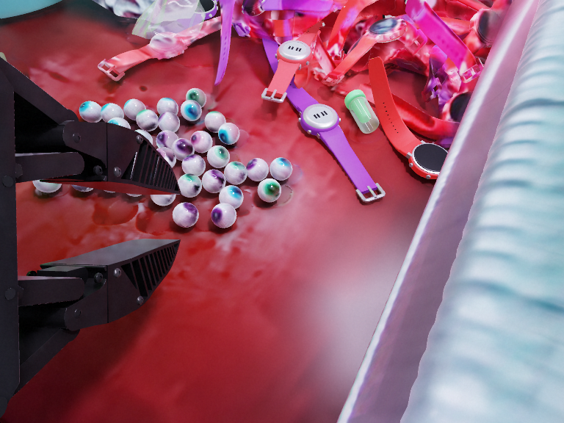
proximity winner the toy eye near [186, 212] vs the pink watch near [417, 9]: toy eye
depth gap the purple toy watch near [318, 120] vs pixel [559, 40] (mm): 176
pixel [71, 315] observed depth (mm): 104
